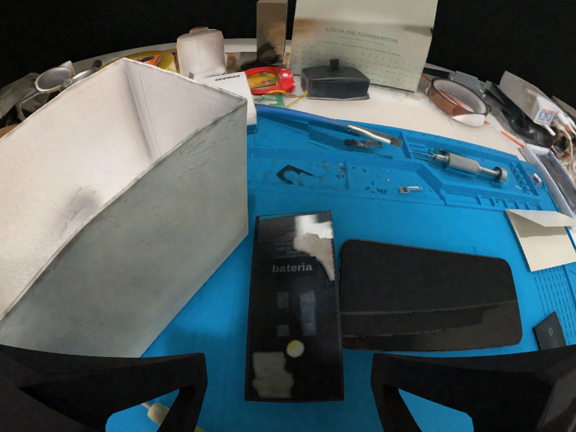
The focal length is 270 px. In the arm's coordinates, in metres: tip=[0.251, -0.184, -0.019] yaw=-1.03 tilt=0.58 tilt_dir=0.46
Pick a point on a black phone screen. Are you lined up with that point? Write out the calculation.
Black phone screen: pixel (445, 304)
Where the gripper would land: (285, 374)
Offset right in the image ≈ 0.094 m
Offset up in the image ≈ 0.031 m
Image right, in the arm's axes = (cos(yaw), sin(yaw)) = (cos(-1.03), sin(-1.03)) = (0.515, -0.857)
Image up, in the arm's axes = (-sin(yaw), cos(yaw)) = (0.857, 0.515)
Move = offset right × image right + offset up × image up = 0.094 × (0.515, -0.857) + 0.031 × (0.857, 0.515) = (0.075, -0.065) m
Goal = tip + move = (0.251, -0.184) + (0.075, -0.065) = (0.326, -0.249) m
Distance to move = √(0.075² + (-0.065)²) = 0.099 m
Lined up (within 0.02 m)? 0.099 ≥ 0.02, so no
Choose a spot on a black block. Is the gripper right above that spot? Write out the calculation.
Black block: pixel (347, 82)
Where the gripper would land: (285, 374)
Offset right in the image ≈ 0.064 m
Offset up in the image ≈ 0.259 m
Image right, in the arm's axes = (cos(yaw), sin(yaw)) = (cos(-1.03), sin(-1.03)) = (0.515, -0.857)
Image up, in the arm's axes = (-sin(yaw), cos(yaw)) = (0.857, 0.515)
Move = offset right × image right + offset up × image up = 0.064 × (0.515, -0.857) + 0.259 × (0.857, 0.515) = (0.255, 0.079) m
Goal = tip + move = (0.251, -0.184) + (0.255, 0.079) = (0.506, -0.105) m
Distance to move = √(0.255² + 0.079²) = 0.267 m
Lined up (within 0.02 m)? 0.267 ≥ 0.02, so no
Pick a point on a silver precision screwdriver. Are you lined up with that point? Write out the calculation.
Silver precision screwdriver: pixel (495, 175)
Where the gripper would land: (285, 374)
Offset right in the image ≈ 0.198 m
Offset up in the image ≈ 0.143 m
Image right, in the arm's axes = (cos(yaw), sin(yaw)) = (cos(-1.03), sin(-1.03)) = (0.515, -0.857)
Image up, in the arm's axes = (-sin(yaw), cos(yaw)) = (0.857, 0.515)
Move = offset right × image right + offset up × image up = 0.198 × (0.515, -0.857) + 0.143 × (0.857, 0.515) = (0.225, -0.096) m
Goal = tip + move = (0.251, -0.184) + (0.225, -0.096) = (0.476, -0.280) m
Distance to move = √(0.225² + (-0.096)²) = 0.245 m
Lined up (within 0.02 m)? 0.245 ≥ 0.02, so no
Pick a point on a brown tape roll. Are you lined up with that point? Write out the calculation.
Brown tape roll: pixel (465, 117)
Where the gripper would land: (285, 374)
Offset right in the image ≈ 0.223 m
Offset up in the image ≈ 0.250 m
Image right, in the arm's axes = (cos(yaw), sin(yaw)) = (cos(-1.03), sin(-1.03)) = (0.515, -0.857)
Image up, in the arm's axes = (-sin(yaw), cos(yaw)) = (0.857, 0.515)
Move = offset right × image right + offset up × image up = 0.223 × (0.515, -0.857) + 0.250 × (0.857, 0.515) = (0.329, -0.062) m
Goal = tip + move = (0.251, -0.184) + (0.329, -0.062) = (0.580, -0.246) m
Distance to move = √(0.329² + (-0.062)²) = 0.335 m
Lined up (within 0.02 m)? 0.335 ≥ 0.02, so no
